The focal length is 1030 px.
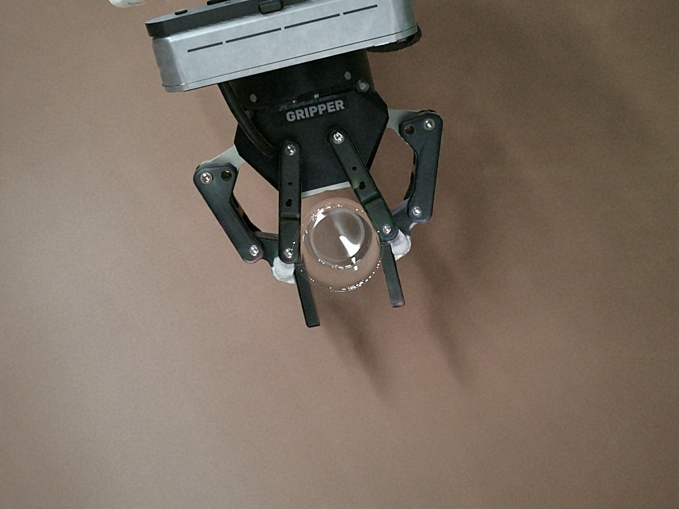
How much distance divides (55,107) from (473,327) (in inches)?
13.26

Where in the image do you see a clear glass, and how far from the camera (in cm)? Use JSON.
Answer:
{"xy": [338, 226], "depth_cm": 58.8}

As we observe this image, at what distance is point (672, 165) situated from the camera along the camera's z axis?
2.281ft

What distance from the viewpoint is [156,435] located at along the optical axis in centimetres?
66.2

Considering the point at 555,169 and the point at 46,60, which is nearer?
the point at 555,169

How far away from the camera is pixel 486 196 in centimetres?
69.8

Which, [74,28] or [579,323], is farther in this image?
[74,28]

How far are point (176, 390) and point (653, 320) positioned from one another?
1.021ft

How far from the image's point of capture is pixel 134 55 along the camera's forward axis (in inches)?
29.59

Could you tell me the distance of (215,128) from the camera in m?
0.728

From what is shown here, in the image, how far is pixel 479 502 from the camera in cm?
63.4

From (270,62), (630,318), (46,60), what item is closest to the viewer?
(270,62)

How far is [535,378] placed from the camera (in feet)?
2.153

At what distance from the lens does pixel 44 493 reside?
65.5cm

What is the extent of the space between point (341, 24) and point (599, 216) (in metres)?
0.296

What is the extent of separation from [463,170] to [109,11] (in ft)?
0.949

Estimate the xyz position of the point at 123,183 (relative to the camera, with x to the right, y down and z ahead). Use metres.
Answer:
(-0.150, -0.049, 0.720)

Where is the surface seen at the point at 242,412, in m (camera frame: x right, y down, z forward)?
(-0.062, 0.101, 0.663)
